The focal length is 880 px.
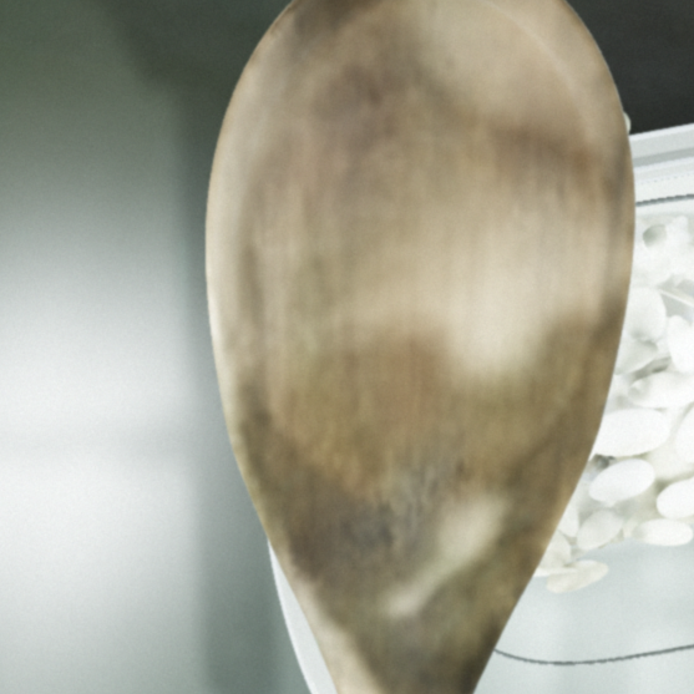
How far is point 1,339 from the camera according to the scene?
0.255m

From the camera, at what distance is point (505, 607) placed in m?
0.114

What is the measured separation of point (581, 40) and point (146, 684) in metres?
0.268

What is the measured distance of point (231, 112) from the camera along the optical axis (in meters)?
0.087

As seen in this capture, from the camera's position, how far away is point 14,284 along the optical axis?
0.819ft

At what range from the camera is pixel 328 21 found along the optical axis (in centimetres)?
8.2

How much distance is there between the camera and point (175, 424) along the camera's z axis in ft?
0.862

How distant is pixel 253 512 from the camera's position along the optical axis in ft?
0.893

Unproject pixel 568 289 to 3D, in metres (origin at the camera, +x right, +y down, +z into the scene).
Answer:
(0.025, -0.007, 0.097)

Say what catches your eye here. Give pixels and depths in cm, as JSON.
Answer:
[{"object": "wooden spoon", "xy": [425, 440], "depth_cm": 10.7}]

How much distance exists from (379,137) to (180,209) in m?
0.157

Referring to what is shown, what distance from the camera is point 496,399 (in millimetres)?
105

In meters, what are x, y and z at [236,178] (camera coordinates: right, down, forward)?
(-0.011, -0.017, 0.089)

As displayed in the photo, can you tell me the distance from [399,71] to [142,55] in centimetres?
15.9
